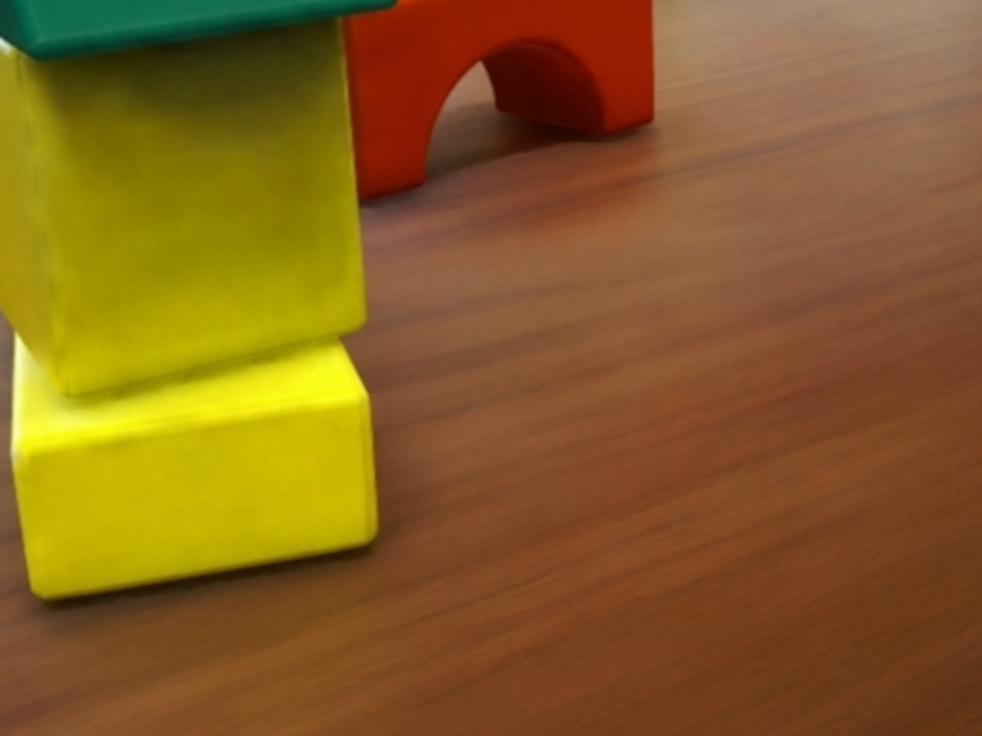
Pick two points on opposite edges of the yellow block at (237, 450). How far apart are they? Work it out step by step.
True size ≈ 2.9 cm
Endpoints: (12, 466), (372, 441)
Size in pixels = √((372 - 12)² + (466 - 441)²) = 361 px
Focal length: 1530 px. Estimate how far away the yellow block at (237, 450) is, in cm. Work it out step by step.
Depth = focal length × true size / size in pixels = 1530 × 2.9 / 361 = 12.3 cm
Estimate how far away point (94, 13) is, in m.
0.111
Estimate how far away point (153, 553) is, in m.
0.125
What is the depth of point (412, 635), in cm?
11.8
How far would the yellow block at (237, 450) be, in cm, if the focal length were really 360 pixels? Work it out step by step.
Depth = focal length × true size / size in pixels = 360 × 2.9 / 361 = 2.9 cm
